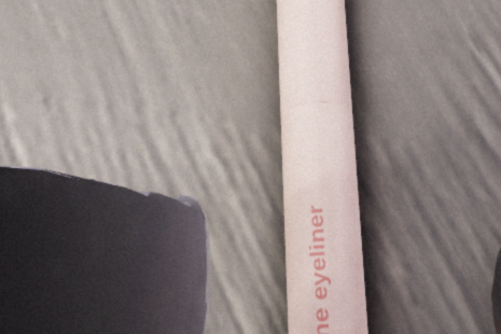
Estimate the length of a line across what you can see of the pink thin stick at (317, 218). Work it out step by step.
Physical size ≈ 1.2 cm
Endpoints: (284, 220), (359, 217)
Size in the image = √((359 − 284)² + (220 − 217)²) = 75 px
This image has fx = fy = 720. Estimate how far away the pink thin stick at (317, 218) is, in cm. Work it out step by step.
Depth = focal length × physical size / size in the image = 720 × 1.2 / 75 = 11.5 cm
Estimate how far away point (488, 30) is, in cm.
13.8
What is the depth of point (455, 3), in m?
0.140
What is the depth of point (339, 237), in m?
0.111
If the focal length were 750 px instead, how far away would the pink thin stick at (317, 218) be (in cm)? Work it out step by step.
Depth = focal length × physical size / size in the image = 750 × 1.2 / 75 = 12.0 cm
